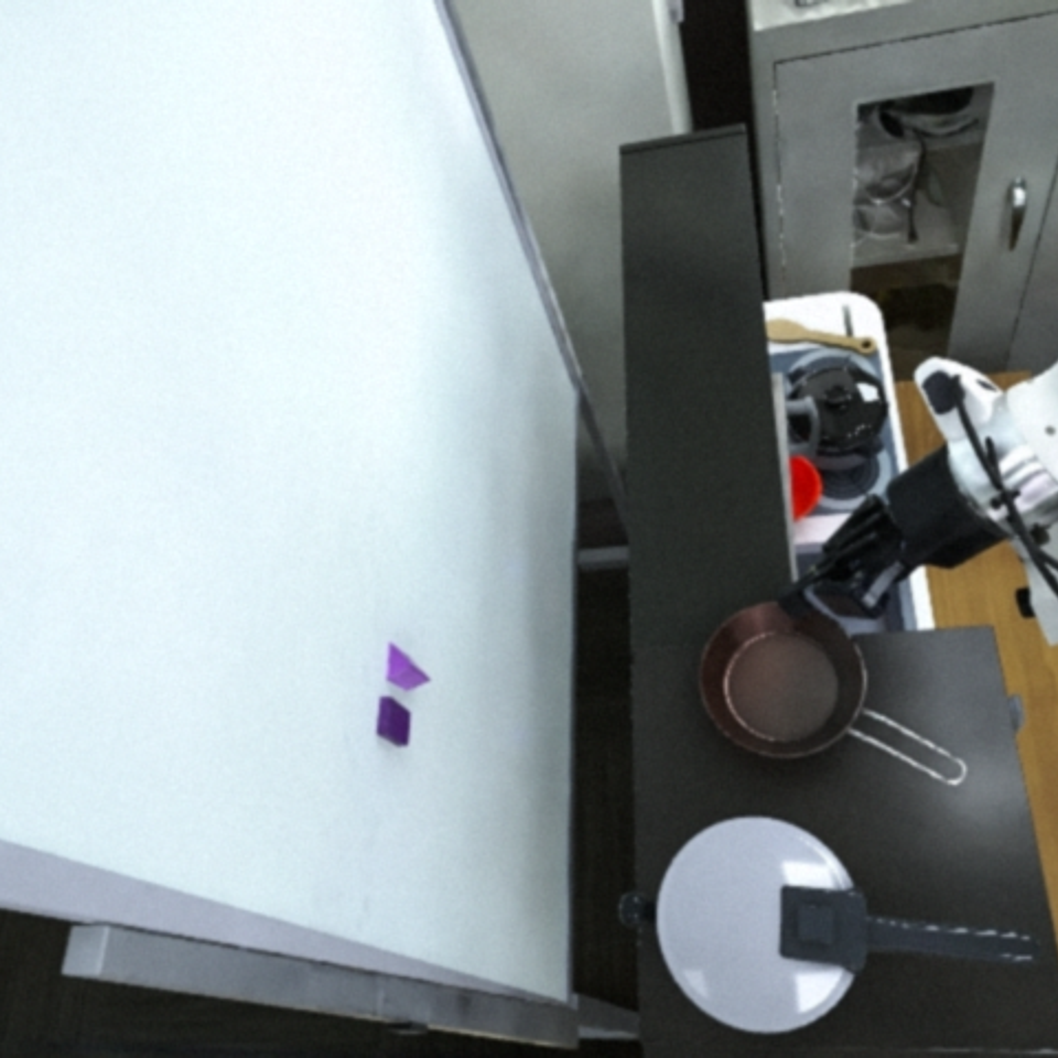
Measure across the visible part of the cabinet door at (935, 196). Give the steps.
Physical size ≈ 43.0 cm
Opposite edges: (780, 205), (1048, 190)
Apparent size = √((1048 - 780)² + (205 - 190)²) = 268 px
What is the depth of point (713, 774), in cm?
78.9
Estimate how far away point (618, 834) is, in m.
2.021
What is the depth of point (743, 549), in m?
0.874
